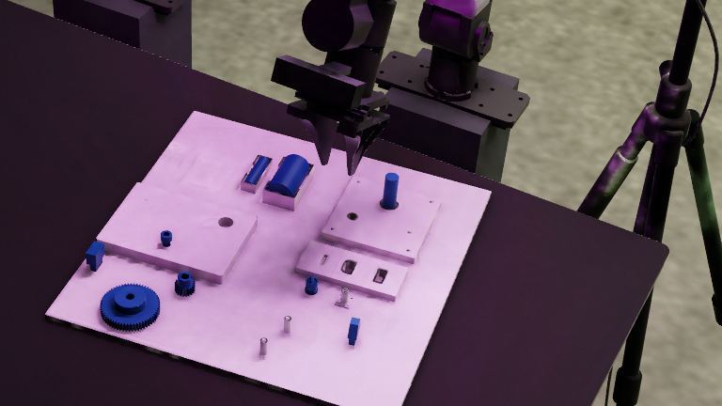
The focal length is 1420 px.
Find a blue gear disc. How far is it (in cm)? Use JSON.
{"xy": [144, 302], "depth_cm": 147.8}
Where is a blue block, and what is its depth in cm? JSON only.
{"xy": [93, 260], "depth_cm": 151.9}
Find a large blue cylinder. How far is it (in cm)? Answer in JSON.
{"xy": [287, 174], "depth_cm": 162.9}
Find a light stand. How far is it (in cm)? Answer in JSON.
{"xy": [674, 85], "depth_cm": 159.2}
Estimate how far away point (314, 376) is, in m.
1.443
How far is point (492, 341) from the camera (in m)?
1.507
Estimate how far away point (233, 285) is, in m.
1.533
